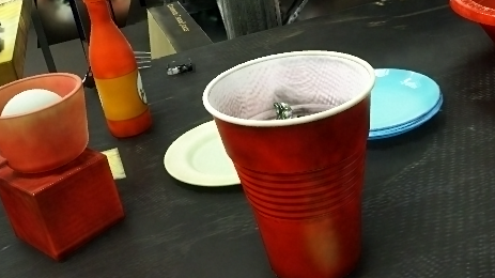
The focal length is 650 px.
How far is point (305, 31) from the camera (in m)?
0.661
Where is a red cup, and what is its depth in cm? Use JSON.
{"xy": [329, 129], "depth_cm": 26.8}
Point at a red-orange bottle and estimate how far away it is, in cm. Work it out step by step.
Position in the image: (122, 74)
Edge pixels: (102, 24), (134, 136)
Size in pixels = sqrt((134 - 102)^2 + (136 - 24)^2) = 116 px
Real size ≈ 8.7 cm
Distance from the camera = focal length * real size / size in pixels = 650 * 8.7 / 116 = 48.7 cm
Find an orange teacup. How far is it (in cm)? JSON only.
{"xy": [33, 132], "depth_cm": 34.4}
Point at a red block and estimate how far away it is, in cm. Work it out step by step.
Position in the image: (89, 190)
Edge pixels: (9, 220), (116, 187)
Size in pixels = sqrt((116 - 9)^2 + (220 - 187)^2) = 112 px
Real size ≈ 6.6 cm
Distance from the camera = focal length * real size / size in pixels = 650 * 6.6 / 112 = 38.3 cm
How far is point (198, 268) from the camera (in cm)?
34.3
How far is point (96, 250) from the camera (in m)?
0.371
